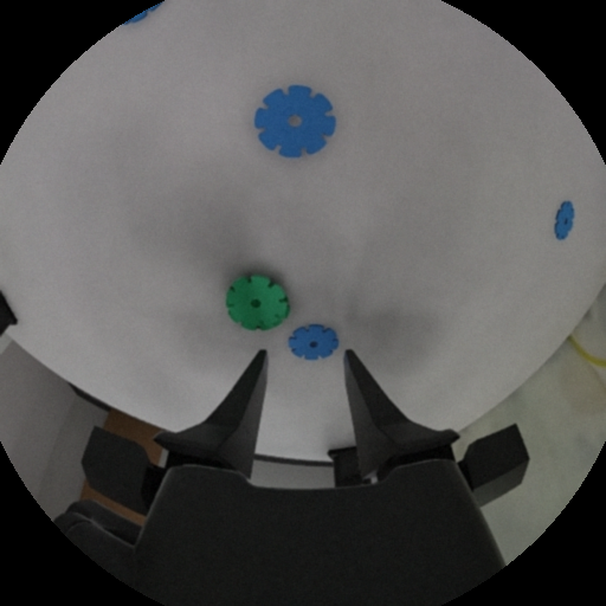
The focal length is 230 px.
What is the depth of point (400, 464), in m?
0.064
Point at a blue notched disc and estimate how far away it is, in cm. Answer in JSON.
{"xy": [271, 124], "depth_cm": 7.3}
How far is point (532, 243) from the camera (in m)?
0.100
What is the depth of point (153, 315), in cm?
13.7
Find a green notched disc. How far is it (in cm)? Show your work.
Location: (270, 297)
Edge pixels: (226, 300), (279, 300)
Apparent size = 279 - 226 = 53 px
Real size ≈ 2.9 cm
Distance = focal length * real size / apparent size = 230 * 2.9 / 53 = 12.6 cm
